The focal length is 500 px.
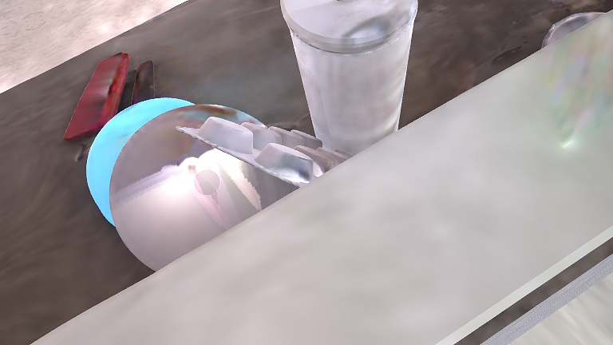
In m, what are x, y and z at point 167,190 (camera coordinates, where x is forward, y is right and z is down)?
(0.720, -0.200, 0.026)

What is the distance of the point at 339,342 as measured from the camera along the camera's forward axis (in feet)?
0.945

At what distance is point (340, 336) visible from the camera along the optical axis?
28.9cm

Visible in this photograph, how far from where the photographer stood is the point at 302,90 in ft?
2.872

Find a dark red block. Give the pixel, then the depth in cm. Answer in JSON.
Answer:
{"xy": [93, 108], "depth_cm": 89.1}

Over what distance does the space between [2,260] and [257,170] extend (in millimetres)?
425

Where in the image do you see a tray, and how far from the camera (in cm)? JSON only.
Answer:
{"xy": [297, 169], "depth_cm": 50.4}

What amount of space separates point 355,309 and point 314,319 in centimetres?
2.5

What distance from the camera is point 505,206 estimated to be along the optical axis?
316 millimetres

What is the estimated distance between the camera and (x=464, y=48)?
34.64 inches

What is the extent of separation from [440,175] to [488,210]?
37mm

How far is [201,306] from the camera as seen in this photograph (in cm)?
30.7

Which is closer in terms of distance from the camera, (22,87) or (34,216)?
(34,216)

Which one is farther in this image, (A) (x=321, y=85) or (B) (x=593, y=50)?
(A) (x=321, y=85)

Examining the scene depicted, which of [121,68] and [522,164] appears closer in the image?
[522,164]

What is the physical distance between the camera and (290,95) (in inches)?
34.38

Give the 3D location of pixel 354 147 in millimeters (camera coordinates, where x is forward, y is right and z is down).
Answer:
(752, 72, -38)

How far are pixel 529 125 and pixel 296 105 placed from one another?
21.77 inches

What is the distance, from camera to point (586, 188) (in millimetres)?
315
